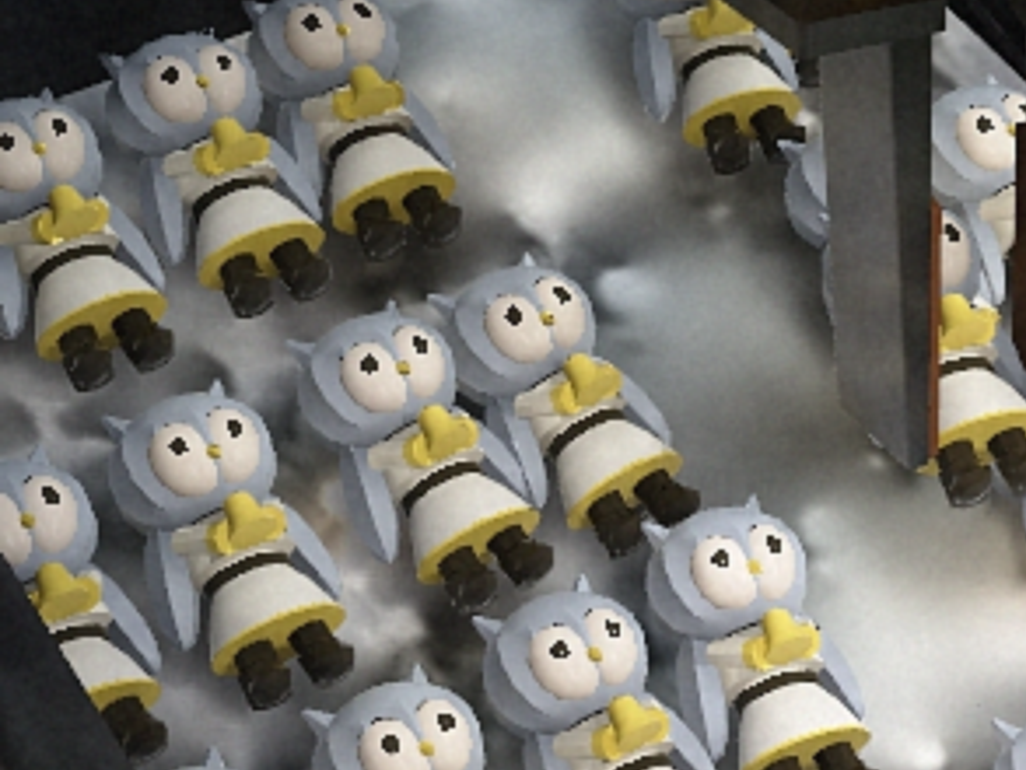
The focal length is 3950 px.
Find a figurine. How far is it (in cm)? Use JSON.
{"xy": [414, 463], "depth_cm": 69.7}
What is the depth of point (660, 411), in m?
0.746
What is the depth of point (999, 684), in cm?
72.3
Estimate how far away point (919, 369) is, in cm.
66.3
